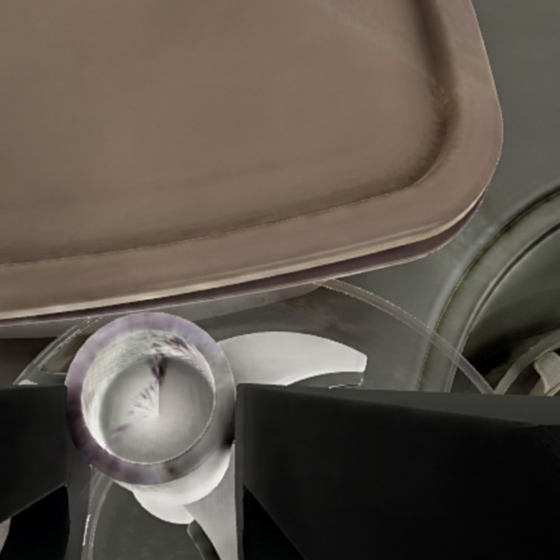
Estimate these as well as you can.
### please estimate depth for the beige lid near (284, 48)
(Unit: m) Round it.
I'd estimate 0.17 m.

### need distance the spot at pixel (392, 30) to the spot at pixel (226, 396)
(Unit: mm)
Roughly 129 mm.

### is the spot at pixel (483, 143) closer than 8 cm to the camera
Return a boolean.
false

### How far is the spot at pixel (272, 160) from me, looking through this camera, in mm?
165 mm or so.

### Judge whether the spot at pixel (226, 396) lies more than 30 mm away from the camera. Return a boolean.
true

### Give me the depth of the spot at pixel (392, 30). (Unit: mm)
Looks like 179 mm.

